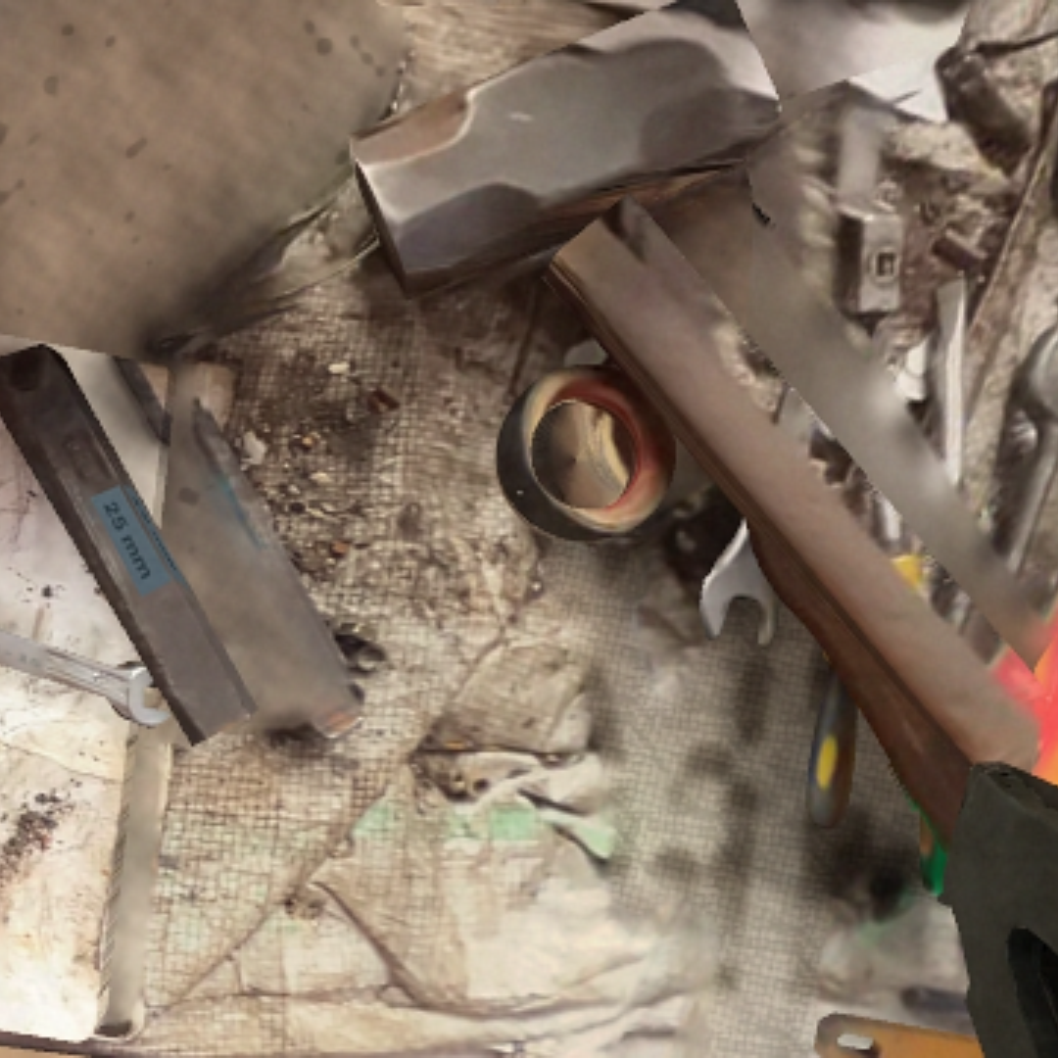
1. How about the dark metal bar, does it exceed 1 centimeter across? Answer yes or no.
yes
2. I'm curious how long the dark metal bar is.
13.7 centimeters
